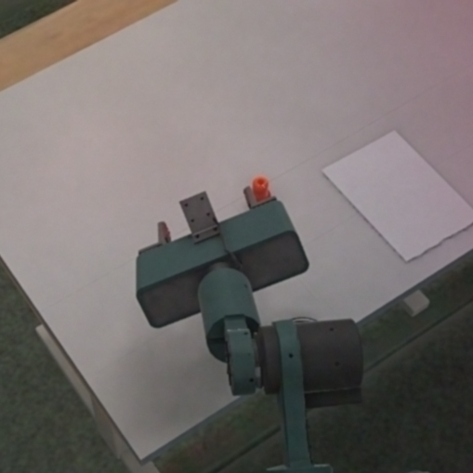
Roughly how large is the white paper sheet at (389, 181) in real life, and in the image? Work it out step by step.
Physical size ≈ 14.5 cm
Endpoints: (359, 149), (443, 239)
Size in the image = √((443 - 359)² + (239 - 149)²) = 123 px
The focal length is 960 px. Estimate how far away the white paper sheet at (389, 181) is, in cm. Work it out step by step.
Distance = focal length · physical size / size in the image = 960 · 14.5 / 123 = 113.2 cm
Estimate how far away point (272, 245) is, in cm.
84.8
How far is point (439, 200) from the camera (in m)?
1.067
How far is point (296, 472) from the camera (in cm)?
70.3
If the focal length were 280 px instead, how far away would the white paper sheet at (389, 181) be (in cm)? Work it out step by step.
Distance = focal length · physical size / size in the image = 280 · 14.5 / 123 = 33.0 cm
